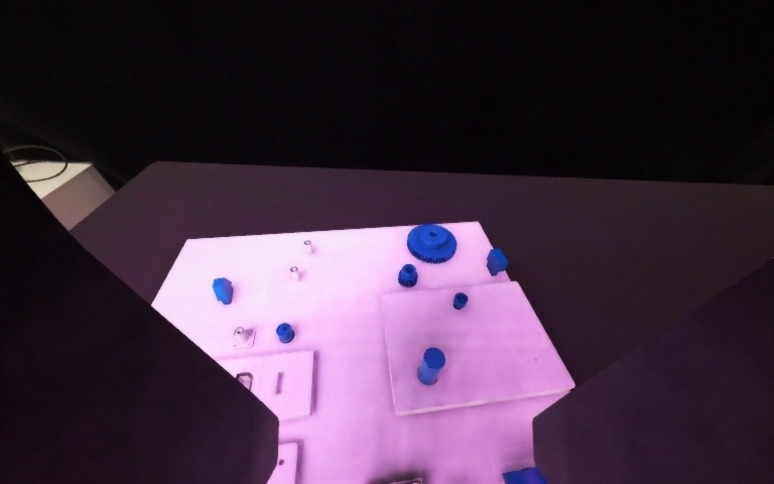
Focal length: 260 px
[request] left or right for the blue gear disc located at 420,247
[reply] right
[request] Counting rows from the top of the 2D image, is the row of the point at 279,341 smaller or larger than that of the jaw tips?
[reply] smaller
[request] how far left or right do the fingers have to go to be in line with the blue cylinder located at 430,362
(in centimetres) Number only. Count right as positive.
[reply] 2.7
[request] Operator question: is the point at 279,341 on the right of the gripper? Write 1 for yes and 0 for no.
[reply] 0
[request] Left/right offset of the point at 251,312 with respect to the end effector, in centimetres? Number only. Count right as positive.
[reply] -14.2
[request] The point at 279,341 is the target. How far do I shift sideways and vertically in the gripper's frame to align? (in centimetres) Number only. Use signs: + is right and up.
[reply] -10.5, -2.5
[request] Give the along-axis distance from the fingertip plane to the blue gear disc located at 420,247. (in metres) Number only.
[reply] 0.246
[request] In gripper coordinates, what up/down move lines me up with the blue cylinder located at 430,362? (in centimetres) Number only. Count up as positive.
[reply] -2.4
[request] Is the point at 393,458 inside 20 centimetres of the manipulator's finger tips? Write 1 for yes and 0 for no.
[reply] 1
